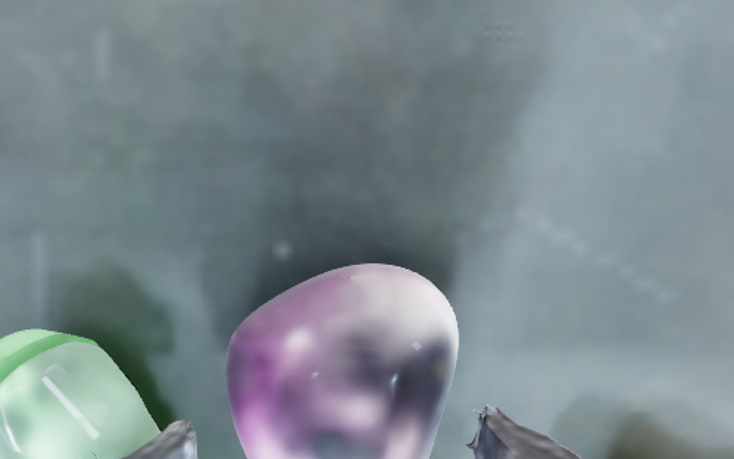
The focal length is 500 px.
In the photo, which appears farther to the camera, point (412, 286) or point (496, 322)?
point (496, 322)

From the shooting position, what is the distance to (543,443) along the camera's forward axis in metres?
0.08

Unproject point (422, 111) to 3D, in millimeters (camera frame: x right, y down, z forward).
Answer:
(10, -21, 91)

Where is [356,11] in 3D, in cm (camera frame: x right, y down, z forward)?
(-0.2, -3.5, 8.3)

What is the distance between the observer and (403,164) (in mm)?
95

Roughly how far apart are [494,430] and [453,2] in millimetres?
72

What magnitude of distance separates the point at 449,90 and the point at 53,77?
0.07m

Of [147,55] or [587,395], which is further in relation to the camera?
[587,395]

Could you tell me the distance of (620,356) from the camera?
117 mm

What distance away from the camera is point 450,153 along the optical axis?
94 mm

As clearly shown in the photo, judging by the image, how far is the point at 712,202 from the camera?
0.333 feet

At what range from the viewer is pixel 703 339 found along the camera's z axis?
0.12m

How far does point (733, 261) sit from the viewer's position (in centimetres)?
10.8

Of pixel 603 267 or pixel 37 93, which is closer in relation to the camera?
pixel 37 93

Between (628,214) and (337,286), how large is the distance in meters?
0.06

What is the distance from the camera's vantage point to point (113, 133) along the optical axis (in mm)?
89

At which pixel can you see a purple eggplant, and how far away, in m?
[336,402], 0.075 m

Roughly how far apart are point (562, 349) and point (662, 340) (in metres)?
0.02
